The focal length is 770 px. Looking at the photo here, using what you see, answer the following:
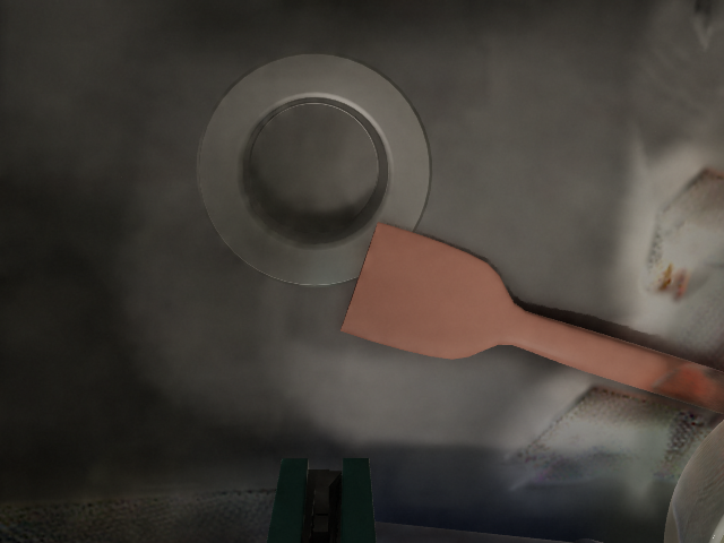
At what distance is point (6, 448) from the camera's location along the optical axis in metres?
0.292

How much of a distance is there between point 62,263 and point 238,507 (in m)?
0.117

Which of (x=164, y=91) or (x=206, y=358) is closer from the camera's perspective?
(x=164, y=91)

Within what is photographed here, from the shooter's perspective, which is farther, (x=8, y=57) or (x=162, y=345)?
(x=162, y=345)

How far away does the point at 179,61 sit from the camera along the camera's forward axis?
269 mm

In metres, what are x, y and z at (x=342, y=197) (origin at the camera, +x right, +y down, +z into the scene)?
(-0.008, -0.029, 0.303)

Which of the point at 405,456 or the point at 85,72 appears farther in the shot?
the point at 405,456

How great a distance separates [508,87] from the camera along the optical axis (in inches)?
11.04

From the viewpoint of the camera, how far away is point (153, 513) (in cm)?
30.3

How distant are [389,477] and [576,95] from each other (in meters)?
0.165

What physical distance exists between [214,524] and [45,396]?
0.082 metres

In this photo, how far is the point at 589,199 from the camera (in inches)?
11.50

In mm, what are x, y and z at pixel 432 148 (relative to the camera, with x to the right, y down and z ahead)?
(26, -45, 283)

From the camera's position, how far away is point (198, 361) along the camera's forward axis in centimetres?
29.2

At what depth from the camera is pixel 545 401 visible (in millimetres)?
308

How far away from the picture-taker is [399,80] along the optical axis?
27.7cm

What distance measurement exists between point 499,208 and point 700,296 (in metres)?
0.090
